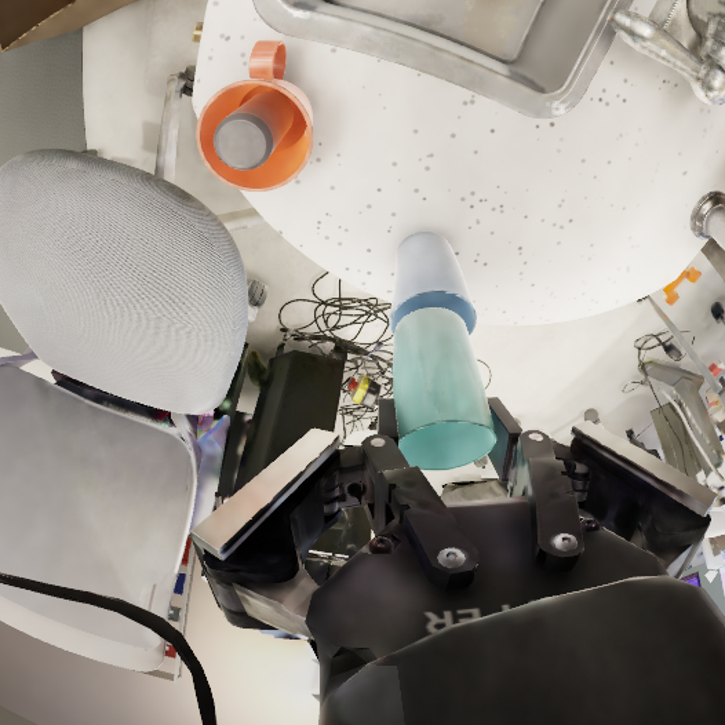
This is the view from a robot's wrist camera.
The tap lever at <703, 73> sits 89 mm from the camera.
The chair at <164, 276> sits 383 mm from the camera.
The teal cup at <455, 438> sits 172 mm from the camera.
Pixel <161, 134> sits 533 mm from the camera.
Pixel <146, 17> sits 436 mm from the camera.
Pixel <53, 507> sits 465 mm from the camera.
